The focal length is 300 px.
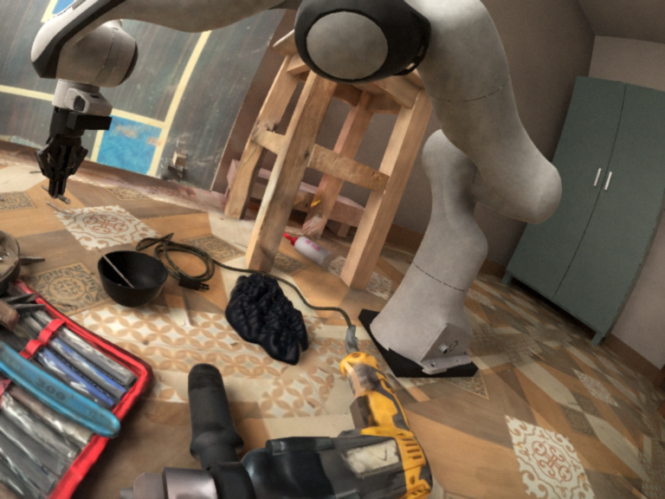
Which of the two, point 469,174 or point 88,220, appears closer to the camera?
point 469,174

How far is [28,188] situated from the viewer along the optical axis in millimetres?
433

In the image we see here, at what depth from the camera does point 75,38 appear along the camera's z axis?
20.3 centimetres

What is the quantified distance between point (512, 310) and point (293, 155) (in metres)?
1.24

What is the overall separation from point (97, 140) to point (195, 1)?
2.048 feet

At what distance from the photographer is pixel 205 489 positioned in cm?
13.1

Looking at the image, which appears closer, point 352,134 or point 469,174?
point 469,174

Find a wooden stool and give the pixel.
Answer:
(300, 132)

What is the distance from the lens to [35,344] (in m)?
0.18

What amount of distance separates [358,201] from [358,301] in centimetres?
77.6

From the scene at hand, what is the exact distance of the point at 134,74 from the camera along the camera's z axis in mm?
564

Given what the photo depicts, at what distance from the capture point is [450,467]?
0.28m

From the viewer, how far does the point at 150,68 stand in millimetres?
576

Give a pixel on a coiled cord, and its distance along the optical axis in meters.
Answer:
(190, 283), 0.433 meters

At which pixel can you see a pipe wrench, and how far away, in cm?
[59, 403], 14.4 cm

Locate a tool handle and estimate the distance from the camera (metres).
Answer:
(86, 369), 0.199 metres

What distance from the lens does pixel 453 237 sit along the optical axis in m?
0.43

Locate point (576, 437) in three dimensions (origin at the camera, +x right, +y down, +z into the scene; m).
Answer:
(0.498, 0.385, 0.383)

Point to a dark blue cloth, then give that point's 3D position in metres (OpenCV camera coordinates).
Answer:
(264,306), at (-0.103, 0.086, 0.443)

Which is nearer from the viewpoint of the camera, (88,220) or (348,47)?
(348,47)

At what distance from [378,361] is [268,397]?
0.22 meters

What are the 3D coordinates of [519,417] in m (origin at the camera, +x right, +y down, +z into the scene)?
(0.346, 0.310, 0.420)
